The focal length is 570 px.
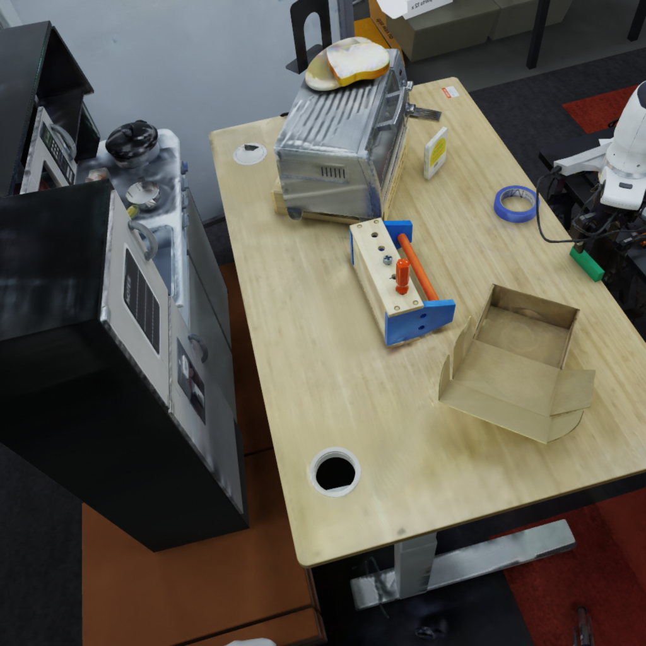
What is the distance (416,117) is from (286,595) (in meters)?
1.351

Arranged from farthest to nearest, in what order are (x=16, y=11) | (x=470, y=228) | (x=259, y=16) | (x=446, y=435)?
(x=259, y=16) > (x=16, y=11) > (x=470, y=228) > (x=446, y=435)

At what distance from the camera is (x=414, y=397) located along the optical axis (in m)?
1.103

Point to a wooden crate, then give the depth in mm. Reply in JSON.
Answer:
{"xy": [406, 137], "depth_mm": 1451}

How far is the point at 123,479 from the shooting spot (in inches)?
47.40

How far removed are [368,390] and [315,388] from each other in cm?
10.6

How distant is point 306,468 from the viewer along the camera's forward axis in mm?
1039

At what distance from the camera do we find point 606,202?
100.0 centimetres

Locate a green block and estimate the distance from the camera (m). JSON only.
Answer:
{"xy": [587, 262], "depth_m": 1.222}

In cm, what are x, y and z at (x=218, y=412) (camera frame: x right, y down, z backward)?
(-26.6, 22.9, -145.9)

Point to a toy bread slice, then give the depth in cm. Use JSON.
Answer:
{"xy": [370, 60], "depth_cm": 126.0}

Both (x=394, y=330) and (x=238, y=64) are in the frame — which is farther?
(x=238, y=64)

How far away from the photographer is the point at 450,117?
1588mm

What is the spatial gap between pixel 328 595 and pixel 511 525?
593 mm

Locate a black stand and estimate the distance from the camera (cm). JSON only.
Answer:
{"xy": [303, 56], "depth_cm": 130.8}

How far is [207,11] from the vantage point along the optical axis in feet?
5.859

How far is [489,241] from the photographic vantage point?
4.314 ft

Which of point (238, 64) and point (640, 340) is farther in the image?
point (238, 64)

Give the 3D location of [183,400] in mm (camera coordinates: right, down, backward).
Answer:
(-276, 154, -1132)

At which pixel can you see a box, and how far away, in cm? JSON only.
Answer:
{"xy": [490, 359], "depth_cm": 103.4}

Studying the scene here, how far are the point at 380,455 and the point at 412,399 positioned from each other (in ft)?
0.422

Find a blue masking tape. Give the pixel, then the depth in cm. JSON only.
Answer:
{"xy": [523, 216], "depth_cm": 132.2}

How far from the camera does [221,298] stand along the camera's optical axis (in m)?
1.935
